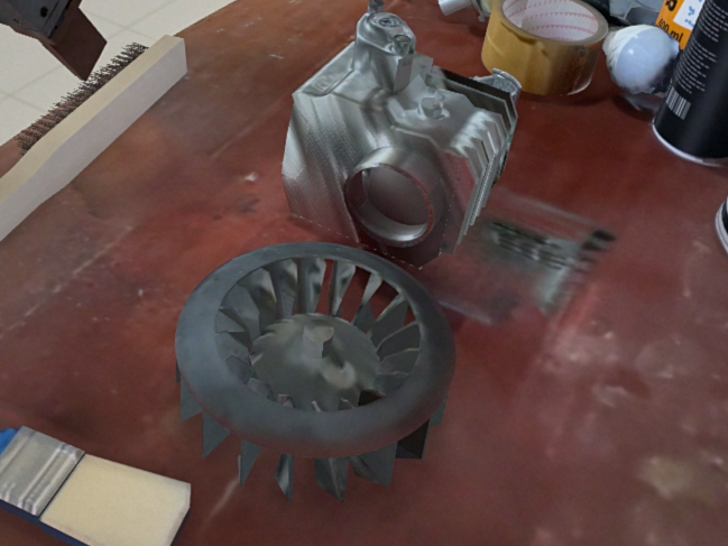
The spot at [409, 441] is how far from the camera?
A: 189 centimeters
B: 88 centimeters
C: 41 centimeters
C
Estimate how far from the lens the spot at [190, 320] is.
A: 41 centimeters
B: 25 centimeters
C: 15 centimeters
A
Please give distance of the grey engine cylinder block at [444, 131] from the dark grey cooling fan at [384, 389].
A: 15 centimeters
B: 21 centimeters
A
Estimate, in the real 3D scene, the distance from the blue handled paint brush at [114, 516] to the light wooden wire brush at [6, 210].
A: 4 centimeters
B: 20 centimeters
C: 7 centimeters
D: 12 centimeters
B
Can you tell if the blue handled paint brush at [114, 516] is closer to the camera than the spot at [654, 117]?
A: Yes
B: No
A
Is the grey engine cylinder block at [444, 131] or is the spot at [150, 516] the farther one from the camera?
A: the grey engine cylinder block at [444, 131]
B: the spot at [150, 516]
A
